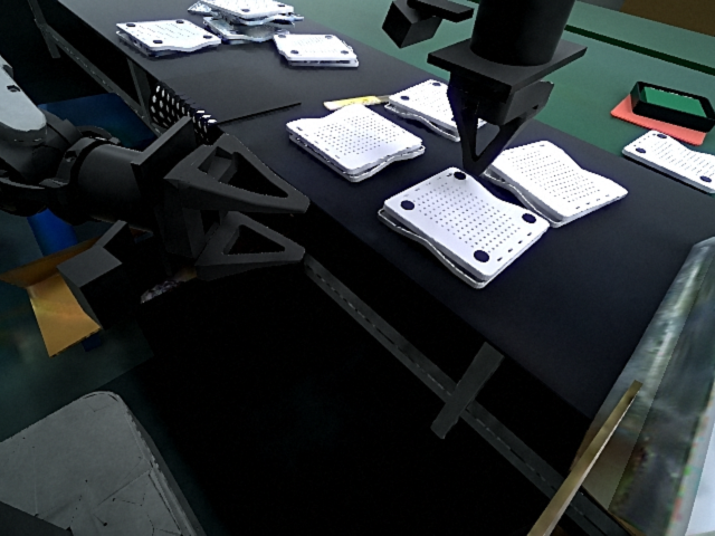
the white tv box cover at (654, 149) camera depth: 48 cm
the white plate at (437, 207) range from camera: 32 cm
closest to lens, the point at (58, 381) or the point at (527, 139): the point at (527, 139)
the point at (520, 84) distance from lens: 23 cm
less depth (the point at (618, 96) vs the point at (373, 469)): the point at (618, 96)
